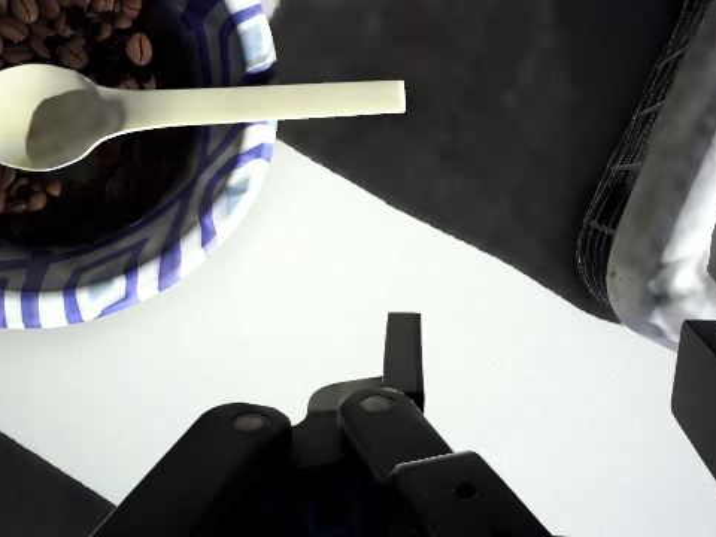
Find the distance between the white spoon seen at [26, 130] and the camera.
(A) 66.2 centimetres
(B) 42.8 centimetres
(C) 102.3 centimetres
(D) 27.7 centimetres
D
Find the distance between the spot at pixel [215, 375] and the camera.
(A) 20.0 centimetres
(B) 43.1 centimetres
(C) 63.3 centimetres
(D) 29.4 centimetres
D
Find the distance between the spot at pixel [254, 457] and the camera.
(A) 10.7 centimetres
(B) 17.4 centimetres
A
Find the distance between the spot at pixel [300, 212] and the camera.
(A) 29.9 centimetres
(B) 14.5 centimetres
A
Find the distance between the spot at pixel [57, 515] and the camera.
(A) 8.7 centimetres
(B) 15.7 centimetres
(C) 28.4 centimetres
C
